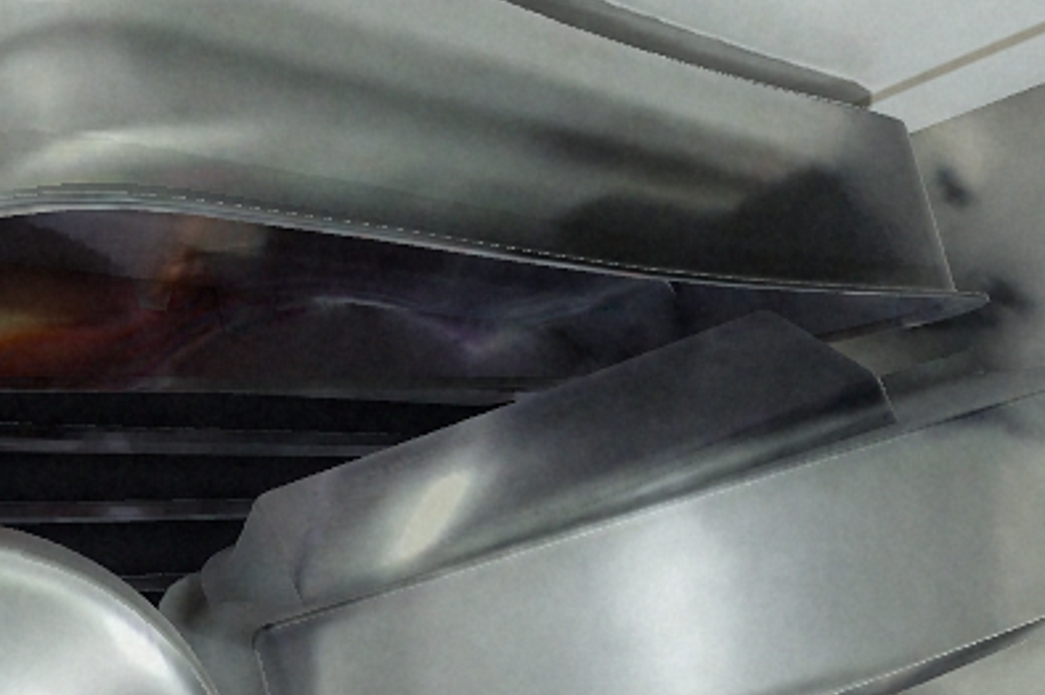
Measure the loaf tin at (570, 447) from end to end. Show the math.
Physical span ≈ 19.2 cm
Endpoints: (206, 562), (851, 359)
Span in the image = √((851 - 206)² + (562 - 359)²) = 676 px
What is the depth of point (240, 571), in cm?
26.4
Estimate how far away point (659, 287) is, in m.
0.41
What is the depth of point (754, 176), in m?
0.26
